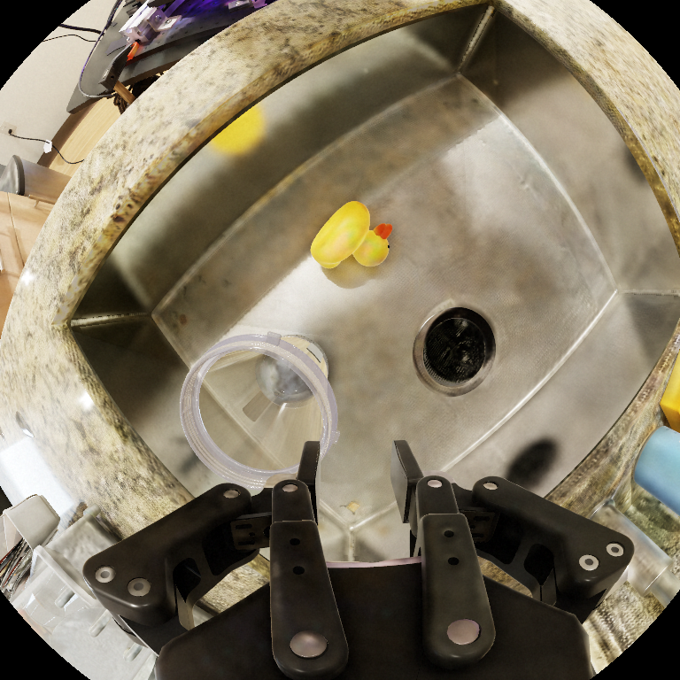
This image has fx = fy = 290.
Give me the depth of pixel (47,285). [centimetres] 15.6 cm
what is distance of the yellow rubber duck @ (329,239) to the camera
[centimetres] 24.6 cm
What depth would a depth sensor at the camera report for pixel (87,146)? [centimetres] 91.4 cm
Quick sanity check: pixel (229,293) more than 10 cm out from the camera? yes
